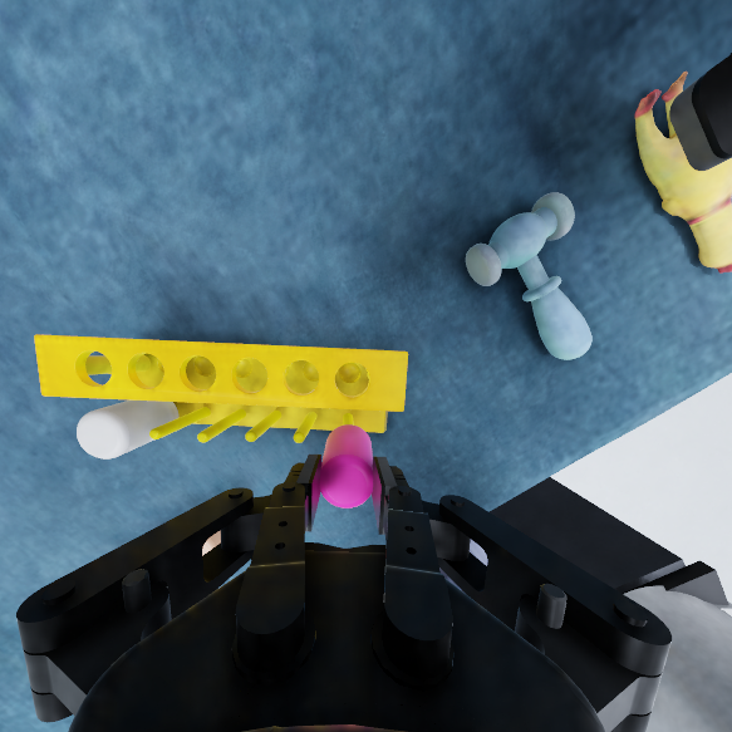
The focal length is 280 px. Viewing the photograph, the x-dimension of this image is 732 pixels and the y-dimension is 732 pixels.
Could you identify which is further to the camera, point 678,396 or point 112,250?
point 678,396

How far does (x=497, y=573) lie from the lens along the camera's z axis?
75mm

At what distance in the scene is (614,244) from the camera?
274mm

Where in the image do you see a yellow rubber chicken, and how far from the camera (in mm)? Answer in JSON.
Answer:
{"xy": [659, 160], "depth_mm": 259}

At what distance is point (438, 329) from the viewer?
0.264 metres

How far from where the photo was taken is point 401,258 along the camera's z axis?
0.261 m

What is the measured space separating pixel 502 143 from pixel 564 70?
0.066 metres

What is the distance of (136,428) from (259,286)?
0.486 feet

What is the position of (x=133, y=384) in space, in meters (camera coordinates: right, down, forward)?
(-0.145, 0.015, 0.162)

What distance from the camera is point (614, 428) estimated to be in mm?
277

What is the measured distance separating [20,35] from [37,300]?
19.6 centimetres

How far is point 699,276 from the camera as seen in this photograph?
0.917 ft

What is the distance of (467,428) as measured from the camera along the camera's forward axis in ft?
0.878

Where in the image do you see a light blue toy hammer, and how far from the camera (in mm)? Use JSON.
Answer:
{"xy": [521, 246], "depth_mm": 233}

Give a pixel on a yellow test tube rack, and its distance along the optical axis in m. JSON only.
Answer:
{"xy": [318, 403], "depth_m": 0.171}

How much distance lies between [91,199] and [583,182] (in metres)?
0.412

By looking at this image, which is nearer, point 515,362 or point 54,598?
point 54,598

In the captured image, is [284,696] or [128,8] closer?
[284,696]

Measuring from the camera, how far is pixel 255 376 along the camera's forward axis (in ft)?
0.788

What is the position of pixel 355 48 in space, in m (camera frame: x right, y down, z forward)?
(-0.011, -0.239, 0.256)
